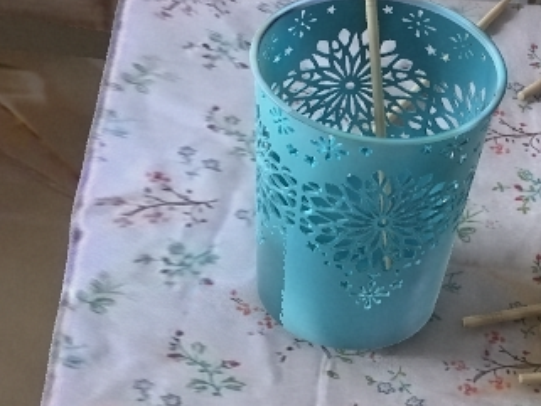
Seen from the camera, the teal perforated utensil cup at 341,236 lies at a depth of 1115mm.
Seen from the camera, the chopstick at 479,320 lies at a depth of 1193mm.
Seen from the camera, the surface at 182,69 lies at a depth of 1351mm.
Seen from the camera, the surface at 159,337 lies at a depth of 1168mm.
